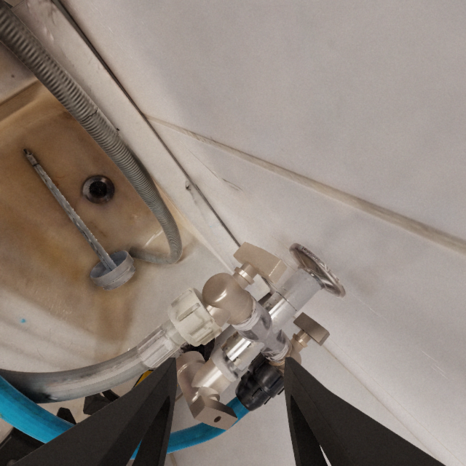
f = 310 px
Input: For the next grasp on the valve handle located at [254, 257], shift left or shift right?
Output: Right
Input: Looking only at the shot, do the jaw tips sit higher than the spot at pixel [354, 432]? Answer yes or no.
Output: Yes
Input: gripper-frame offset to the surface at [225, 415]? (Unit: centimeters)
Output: 0.4 cm left, then 7.9 cm down, then 5.1 cm forward
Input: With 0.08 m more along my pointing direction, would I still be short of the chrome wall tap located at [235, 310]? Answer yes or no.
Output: No
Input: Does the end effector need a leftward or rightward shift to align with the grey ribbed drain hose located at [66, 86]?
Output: Left
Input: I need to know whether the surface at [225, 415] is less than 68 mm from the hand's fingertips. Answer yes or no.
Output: No
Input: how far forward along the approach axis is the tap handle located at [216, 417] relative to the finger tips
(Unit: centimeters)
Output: 5.1 cm
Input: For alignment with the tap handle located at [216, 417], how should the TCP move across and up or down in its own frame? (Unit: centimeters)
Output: 1.0 cm left, then 8.1 cm down
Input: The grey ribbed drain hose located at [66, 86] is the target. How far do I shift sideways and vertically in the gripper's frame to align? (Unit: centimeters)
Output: 16.1 cm left, then 14.3 cm up
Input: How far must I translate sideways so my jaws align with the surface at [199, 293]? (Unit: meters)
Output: 0.021 m left
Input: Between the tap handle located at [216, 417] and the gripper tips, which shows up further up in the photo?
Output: The gripper tips
